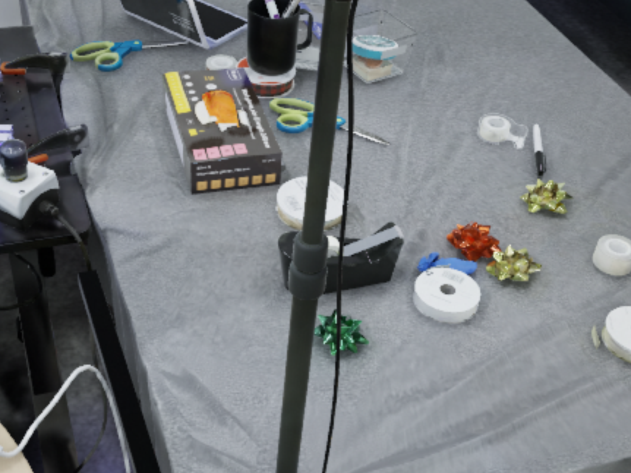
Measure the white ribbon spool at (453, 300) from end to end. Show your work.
Real size ≈ 8.5 cm
Edges: (417, 277), (474, 313)
Size in the image = √((474 - 417)² + (313 - 277)²) = 67 px
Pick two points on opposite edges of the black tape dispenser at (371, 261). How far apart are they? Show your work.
Real size ≈ 6.2 cm
Edges: (367, 237), (376, 283)
Size in the image = √((376 - 367)² + (283 - 237)²) = 47 px
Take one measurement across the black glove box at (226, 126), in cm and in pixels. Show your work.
Real size ≈ 13.7 cm
Edges: (175, 143), (264, 115)
Size in the image = √((264 - 175)² + (143 - 115)²) = 93 px
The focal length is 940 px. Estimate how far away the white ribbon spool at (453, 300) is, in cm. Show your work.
Distance = focal length · real size / size in the image = 940 · 8.5 / 67 = 119.3 cm
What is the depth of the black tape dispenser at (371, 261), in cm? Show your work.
Distance = focal length · real size / size in the image = 940 · 6.2 / 47 = 124.0 cm
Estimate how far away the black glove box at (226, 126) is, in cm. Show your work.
Distance = focal length · real size / size in the image = 940 · 13.7 / 93 = 138.5 cm
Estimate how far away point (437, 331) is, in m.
1.154
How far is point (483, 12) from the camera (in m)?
1.795
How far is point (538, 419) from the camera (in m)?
1.055
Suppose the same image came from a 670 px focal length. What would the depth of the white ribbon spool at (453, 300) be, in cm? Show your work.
Distance = focal length · real size / size in the image = 670 · 8.5 / 67 = 85.0 cm
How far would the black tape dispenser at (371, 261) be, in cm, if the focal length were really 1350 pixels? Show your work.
Distance = focal length · real size / size in the image = 1350 · 6.2 / 47 = 178.1 cm
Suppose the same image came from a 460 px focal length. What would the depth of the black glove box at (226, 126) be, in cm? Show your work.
Distance = focal length · real size / size in the image = 460 · 13.7 / 93 = 67.8 cm
